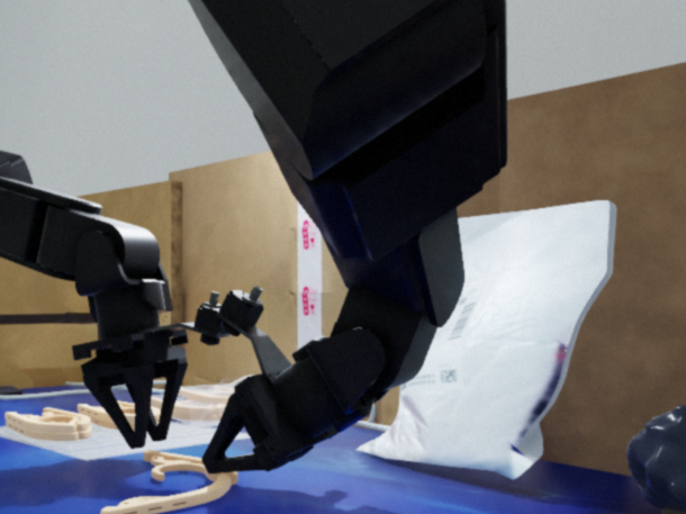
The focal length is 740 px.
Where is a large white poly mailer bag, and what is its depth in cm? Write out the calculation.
Position in the image: (512, 262)
Endpoints: (444, 465), (543, 208)
Apparent span = √((543 − 444)² + (465 − 208)²) = 275 px
Actual span ≈ 26.3 cm
Depth = focal length × actual span ÷ apparent span = 740 × 26.3 ÷ 275 = 70.8 cm
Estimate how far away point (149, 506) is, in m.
0.529
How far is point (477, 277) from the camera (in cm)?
73.0
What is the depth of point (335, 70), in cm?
26.7
